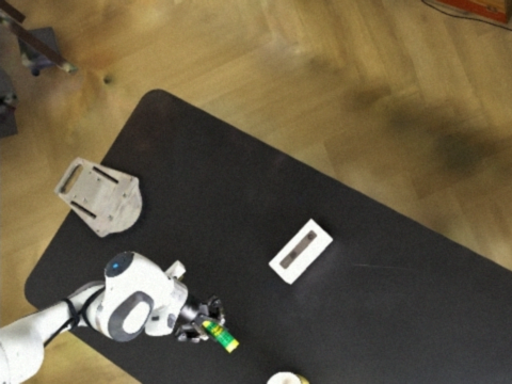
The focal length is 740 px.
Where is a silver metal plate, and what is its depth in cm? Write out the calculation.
Position in the image: (116, 202)
Opposite edges: (80, 217), (124, 172)
Size in pixels = √((124 − 80)² + (217 − 172)²) = 63 px
Real size ≈ 17.0 cm
Depth = focal length × real size / size in pixels = 740 × 17.0 / 63 = 199.7 cm
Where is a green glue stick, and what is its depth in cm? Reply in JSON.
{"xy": [219, 333], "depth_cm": 178.3}
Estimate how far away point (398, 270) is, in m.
1.804
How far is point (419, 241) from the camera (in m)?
1.810
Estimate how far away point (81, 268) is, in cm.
202.2
